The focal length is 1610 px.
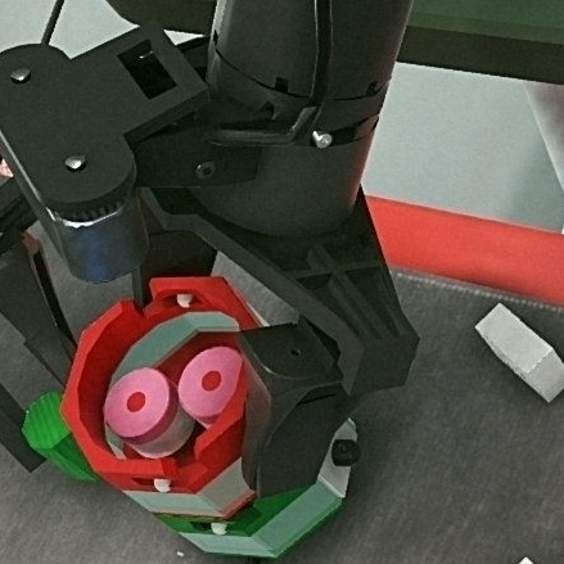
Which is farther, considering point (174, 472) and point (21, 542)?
point (21, 542)

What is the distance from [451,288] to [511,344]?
61 millimetres

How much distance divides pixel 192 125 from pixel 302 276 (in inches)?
2.31

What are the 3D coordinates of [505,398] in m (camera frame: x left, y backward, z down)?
(-0.084, -0.609, 0.044)

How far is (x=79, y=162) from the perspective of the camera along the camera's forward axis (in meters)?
0.442

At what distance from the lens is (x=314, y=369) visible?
49.0 centimetres

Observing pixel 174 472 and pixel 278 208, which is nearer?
pixel 278 208

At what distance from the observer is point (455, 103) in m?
1.740

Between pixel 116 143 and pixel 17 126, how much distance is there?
3.2cm

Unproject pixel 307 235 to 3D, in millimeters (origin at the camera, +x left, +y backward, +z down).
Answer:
(-8, -507, -15)

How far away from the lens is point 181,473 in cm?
55.3

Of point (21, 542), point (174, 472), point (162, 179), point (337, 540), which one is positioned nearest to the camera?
point (162, 179)

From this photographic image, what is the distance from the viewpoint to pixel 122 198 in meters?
0.440

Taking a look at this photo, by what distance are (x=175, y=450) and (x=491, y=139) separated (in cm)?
115.7

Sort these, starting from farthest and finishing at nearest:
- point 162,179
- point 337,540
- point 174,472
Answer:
point 337,540 > point 174,472 > point 162,179

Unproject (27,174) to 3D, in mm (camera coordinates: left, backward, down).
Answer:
(70, -444, -30)

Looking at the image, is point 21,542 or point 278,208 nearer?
point 278,208

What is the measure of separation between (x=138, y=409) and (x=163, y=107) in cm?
15.6

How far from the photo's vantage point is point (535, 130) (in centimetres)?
167.6

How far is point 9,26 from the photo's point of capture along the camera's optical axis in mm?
2142

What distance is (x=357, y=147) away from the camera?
0.496 metres

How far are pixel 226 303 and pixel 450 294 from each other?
0.116m

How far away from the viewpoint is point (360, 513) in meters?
0.613
